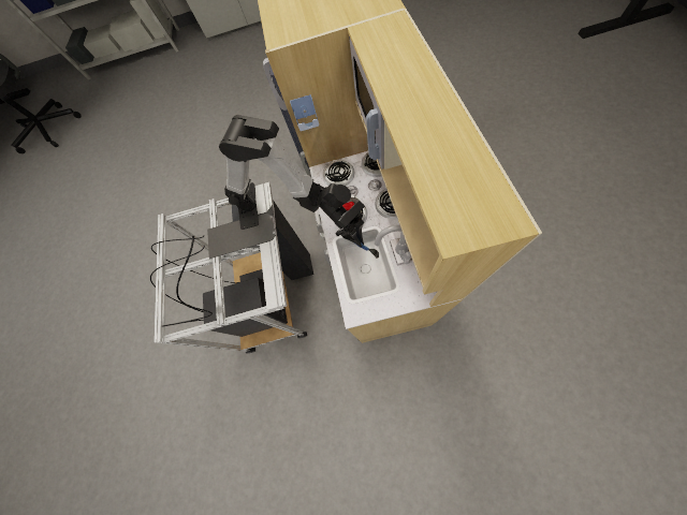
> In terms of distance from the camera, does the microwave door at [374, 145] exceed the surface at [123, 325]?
No
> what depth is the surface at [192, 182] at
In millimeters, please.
Roughly 2032 millimetres
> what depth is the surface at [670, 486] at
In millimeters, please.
Roughly 1044 millimetres
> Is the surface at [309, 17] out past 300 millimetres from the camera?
Yes
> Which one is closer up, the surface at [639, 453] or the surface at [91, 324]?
The surface at [639, 453]
